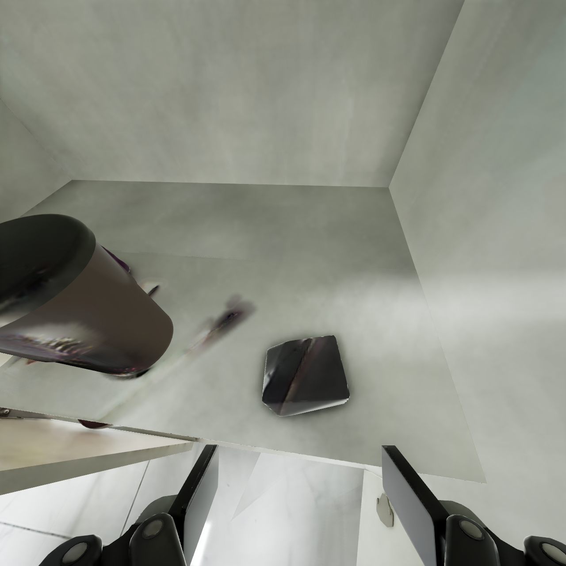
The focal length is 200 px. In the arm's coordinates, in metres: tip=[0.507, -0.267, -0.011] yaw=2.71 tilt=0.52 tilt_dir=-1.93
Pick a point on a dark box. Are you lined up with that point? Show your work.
Dark box: pixel (291, 383)
Where the gripper would land: (296, 440)
Gap right in the picture ≈ -0.003 m
Gap up in the picture ≈ 0.042 m
Picture right, in the arm's axes = (cos(yaw), sin(yaw)) = (cos(2.71), sin(2.71)) = (-0.908, 0.418)
Picture up, in the arm's axes = (-sin(yaw), cos(yaw)) = (-0.418, -0.908)
Move = gap right × picture right + gap up × picture up = -0.003 × (-0.908, 0.418) + 0.042 × (-0.418, -0.908) = (-0.015, -0.039) m
Target = tip + move = (0.507, -0.267) + (-0.015, -0.039) = (0.492, -0.306) m
Distance to move = √((-0.015)² + (-0.039)²) = 0.042 m
Lined up (within 0.02 m)? 0.042 ≥ 0.02, so no
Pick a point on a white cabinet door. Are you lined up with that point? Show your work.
White cabinet door: pixel (69, 448)
Where the gripper would land: (296, 440)
Gap right in the picture ≈ -0.266 m
Gap up in the picture ≈ -0.011 m
Picture right, in the arm's axes = (cos(yaw), sin(yaw)) = (cos(2.71), sin(2.71)) = (-0.908, 0.418)
Picture up, in the arm's axes = (-sin(yaw), cos(yaw)) = (-0.418, -0.908)
Move = gap right × picture right + gap up × picture up = -0.266 × (-0.908, 0.418) + (-0.011) × (-0.418, -0.908) = (0.246, -0.101) m
Target = tip + move = (0.507, -0.267) + (0.246, -0.101) = (0.753, -0.368) m
Distance to move = √(0.246² + (-0.101)²) = 0.266 m
Lined up (within 0.02 m)? 0.266 ≥ 0.02, so no
